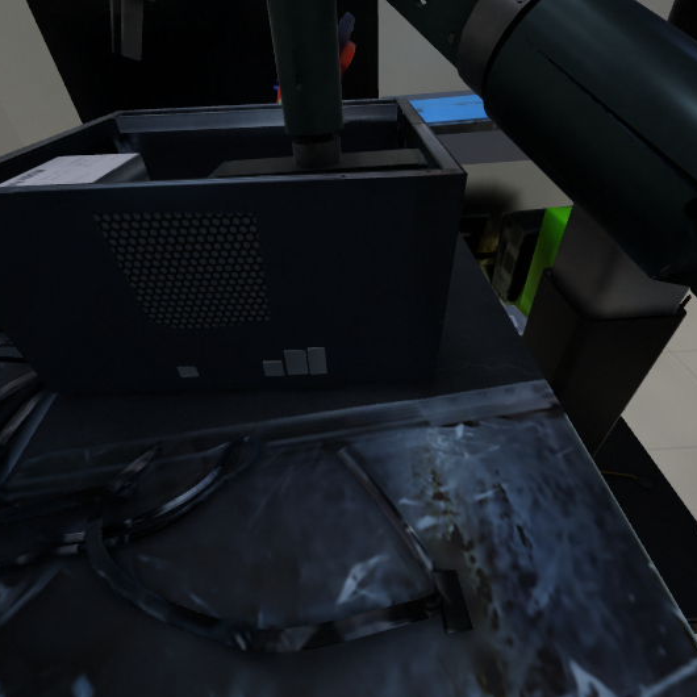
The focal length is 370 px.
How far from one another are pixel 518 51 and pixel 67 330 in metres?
0.354

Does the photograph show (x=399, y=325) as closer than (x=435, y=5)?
No

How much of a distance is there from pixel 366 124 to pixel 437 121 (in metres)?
0.813

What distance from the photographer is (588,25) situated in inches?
4.46

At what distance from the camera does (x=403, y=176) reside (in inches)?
8.83

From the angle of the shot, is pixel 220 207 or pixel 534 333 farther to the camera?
pixel 534 333

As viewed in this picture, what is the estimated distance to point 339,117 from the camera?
0.235 m

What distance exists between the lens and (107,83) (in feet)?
2.626

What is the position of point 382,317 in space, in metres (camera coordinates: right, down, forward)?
(0.027, -0.028, 0.299)

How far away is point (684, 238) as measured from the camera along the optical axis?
10.9 centimetres

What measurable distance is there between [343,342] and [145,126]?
1.215 ft

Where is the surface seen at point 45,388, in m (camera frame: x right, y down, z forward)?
(-0.304, 0.036, 0.374)

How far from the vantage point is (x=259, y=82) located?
84.3 centimetres

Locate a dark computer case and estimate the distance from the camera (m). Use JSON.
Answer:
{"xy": [142, 280], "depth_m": 0.273}

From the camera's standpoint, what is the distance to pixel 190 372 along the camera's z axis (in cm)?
34.0

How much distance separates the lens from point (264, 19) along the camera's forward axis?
2.518 ft

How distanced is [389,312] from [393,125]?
312mm

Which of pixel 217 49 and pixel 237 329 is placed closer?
pixel 237 329
